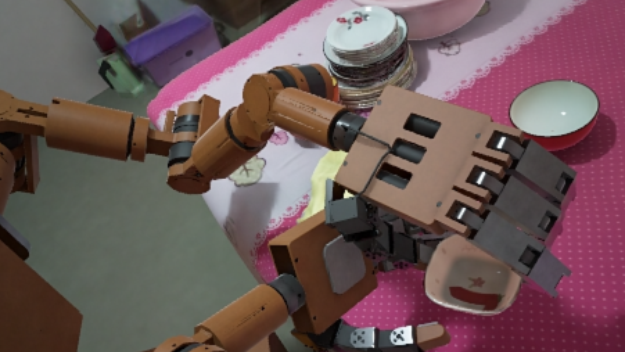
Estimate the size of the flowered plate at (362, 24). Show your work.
True size: about 13.7 cm
Edges: (327, 40), (394, 17)
Size in pixels = sqrt((394 - 327)^2 + (40 - 17)^2) = 71 px
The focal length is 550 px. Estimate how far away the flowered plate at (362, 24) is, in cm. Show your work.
Distance = focal length * true size / size in pixels = 550 * 13.7 / 71 = 106.1 cm
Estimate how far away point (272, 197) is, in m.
1.079
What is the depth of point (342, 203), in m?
0.557
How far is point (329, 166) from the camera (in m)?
1.047
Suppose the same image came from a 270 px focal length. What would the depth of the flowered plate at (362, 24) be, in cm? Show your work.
Distance = focal length * true size / size in pixels = 270 * 13.7 / 71 = 52.1 cm
